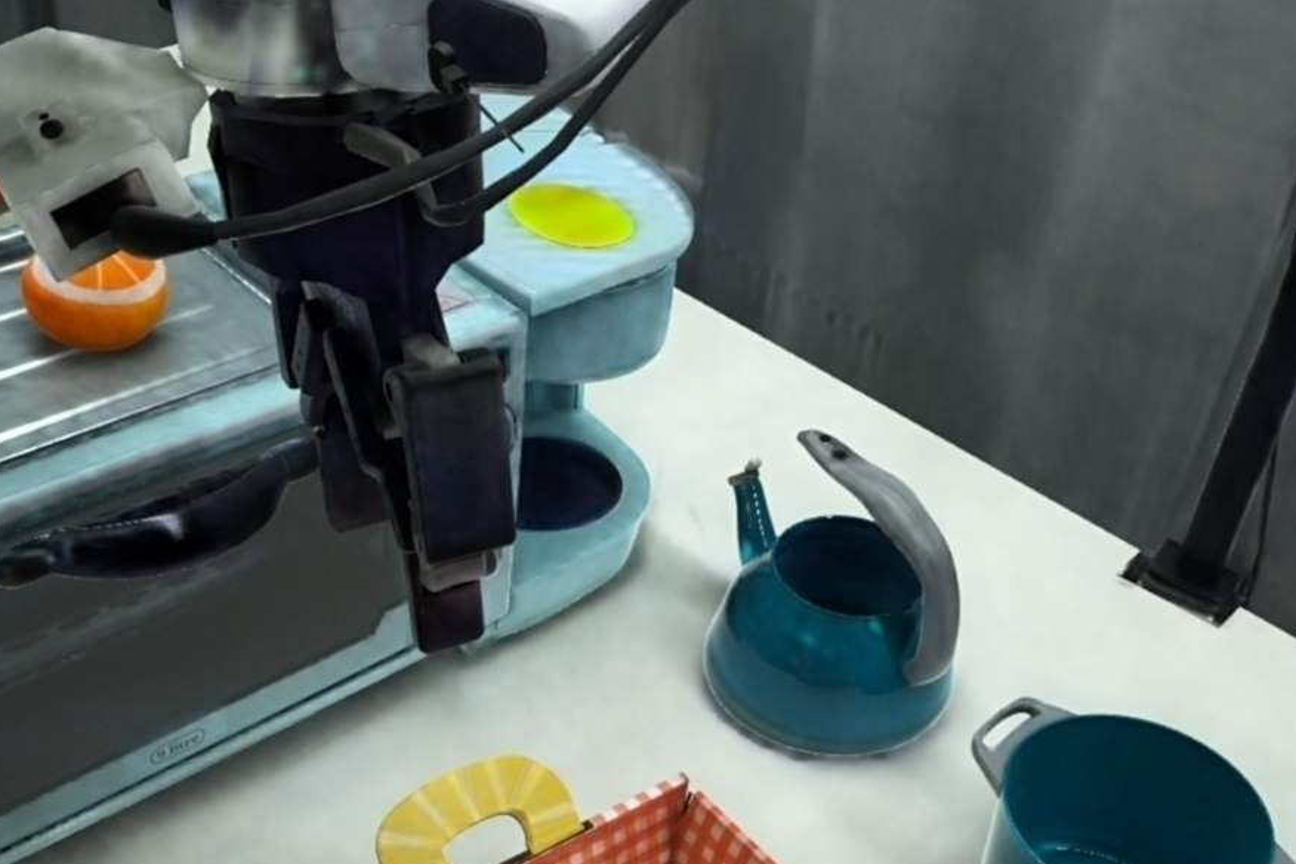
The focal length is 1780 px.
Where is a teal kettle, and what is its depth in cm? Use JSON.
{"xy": [858, 678], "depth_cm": 83.4}
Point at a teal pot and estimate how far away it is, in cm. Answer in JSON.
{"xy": [1144, 854], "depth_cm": 81.6}
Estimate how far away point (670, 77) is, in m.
1.48
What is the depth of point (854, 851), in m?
0.81
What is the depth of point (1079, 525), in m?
1.03
